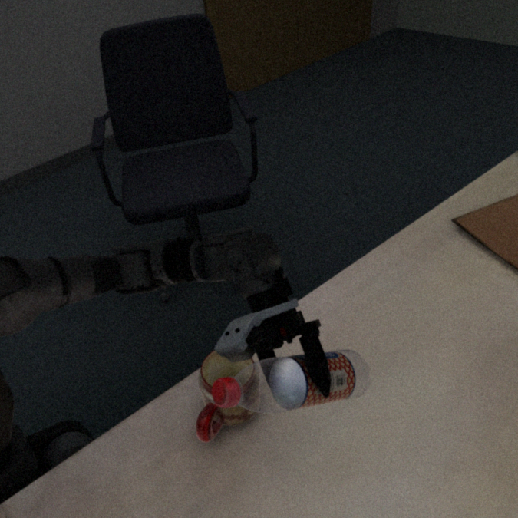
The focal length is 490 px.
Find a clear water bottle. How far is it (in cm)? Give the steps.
Position in the image: (291, 377)
Opposite edges: (296, 355), (304, 407)
Span in the image = sqrt((304 - 296)^2 + (407 - 355)^2) = 53 px
True span ≈ 6.2 cm
Depth = focal length * true span / span in the image = 490 * 6.2 / 53 = 57.3 cm
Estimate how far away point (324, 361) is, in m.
0.572
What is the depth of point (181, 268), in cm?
65.0
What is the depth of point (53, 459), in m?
0.812
